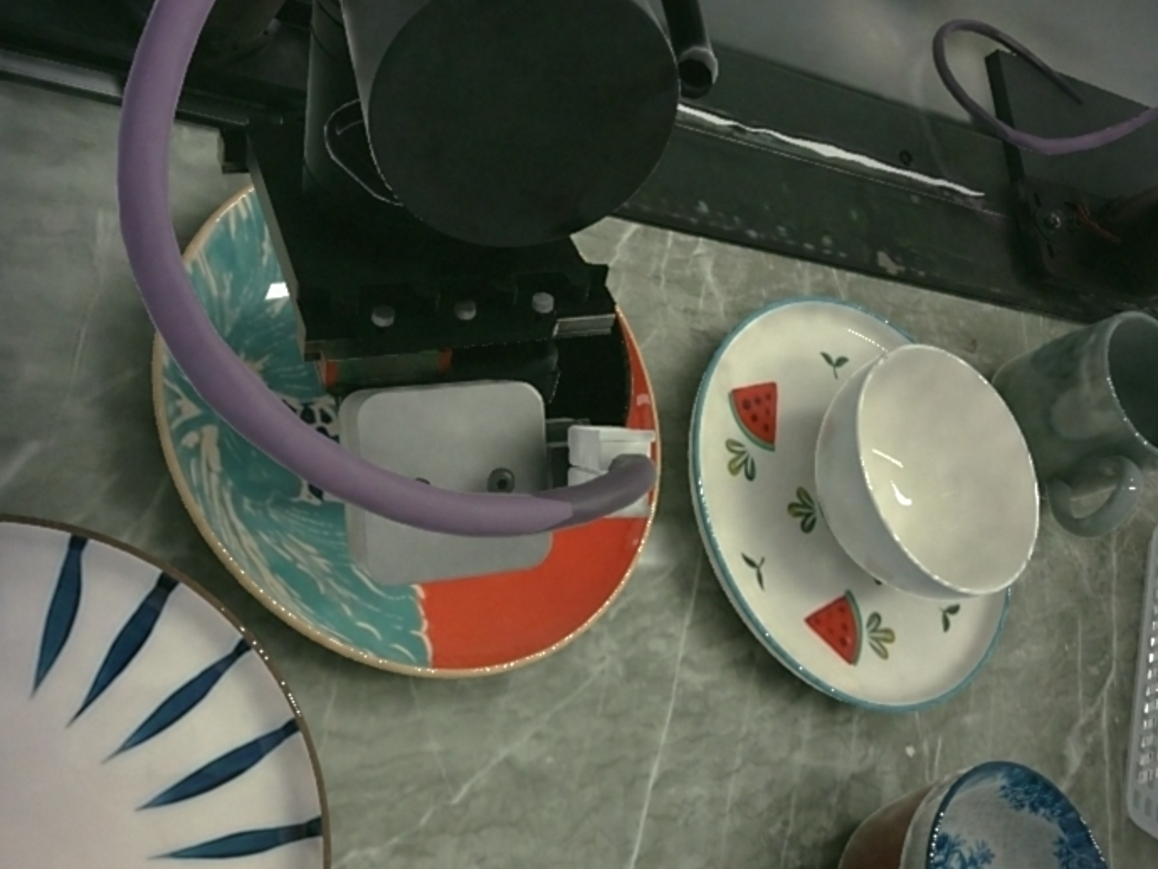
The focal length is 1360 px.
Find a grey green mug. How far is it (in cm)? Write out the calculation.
Pixel: (1115, 436)
Edge pixels: (1073, 331), (1142, 491)
Span in pixels = sqrt((1142 - 1073)^2 + (491 - 331)^2) = 174 px
Physical span: about 9.5 cm
Distance = focal length * physical span / span in pixels = 1360 * 9.5 / 174 = 74.3 cm
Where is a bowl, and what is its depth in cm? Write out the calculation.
Pixel: (905, 439)
Edge pixels: (926, 344), (926, 597)
Span in pixels = 597 - 344 = 253 px
Physical span: about 12.1 cm
Distance = focal length * physical span / span in pixels = 1360 * 12.1 / 253 = 65.0 cm
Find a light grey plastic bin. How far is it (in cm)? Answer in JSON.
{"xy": [1157, 804], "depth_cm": 70.1}
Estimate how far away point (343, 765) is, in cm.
49.3
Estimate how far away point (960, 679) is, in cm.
65.8
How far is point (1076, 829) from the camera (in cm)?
59.9
